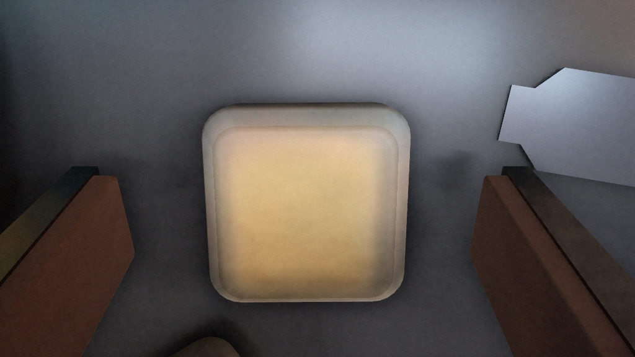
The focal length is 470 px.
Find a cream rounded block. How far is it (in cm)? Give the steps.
Pixel: (341, 166)
Edge pixels: (205, 202), (407, 201)
Span in pixels = √((407 - 205)² + (202 - 201)²) = 202 px
Physical span ≈ 3.2 cm
Distance from the camera = focal length · physical span / span in pixels = 470 · 3.2 / 202 = 7.4 cm
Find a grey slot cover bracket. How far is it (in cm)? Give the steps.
Pixel: (555, 118)
Edge pixels: (564, 174), (581, 70)
Span in pixels = √((581 - 564)² + (174 - 70)²) = 105 px
Physical span ≈ 1.8 cm
Distance from the camera = focal length · physical span / span in pixels = 470 · 1.8 / 105 = 8.1 cm
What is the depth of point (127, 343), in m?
0.10
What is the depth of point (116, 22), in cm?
8.1
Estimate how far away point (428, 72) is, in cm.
8.3
